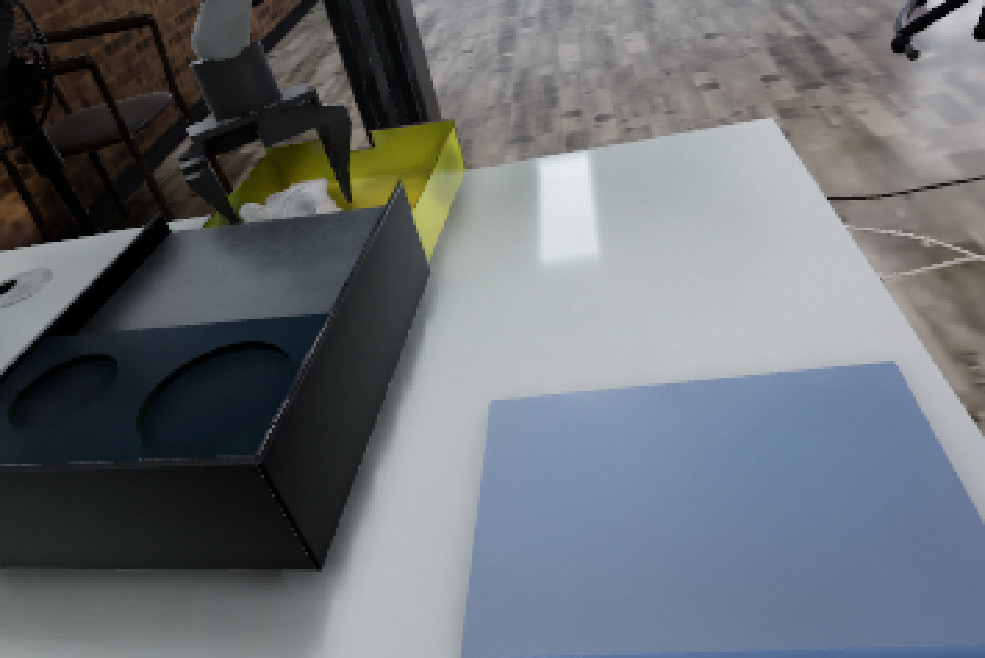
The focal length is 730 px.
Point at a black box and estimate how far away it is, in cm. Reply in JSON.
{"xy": [212, 406], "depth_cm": 36.2}
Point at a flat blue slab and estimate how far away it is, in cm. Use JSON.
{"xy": [667, 501], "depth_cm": 33.1}
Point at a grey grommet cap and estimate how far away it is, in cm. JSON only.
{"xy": [29, 287], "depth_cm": 68.8}
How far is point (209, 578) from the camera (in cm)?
36.5
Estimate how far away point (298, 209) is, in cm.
63.3
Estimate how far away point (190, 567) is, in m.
0.369
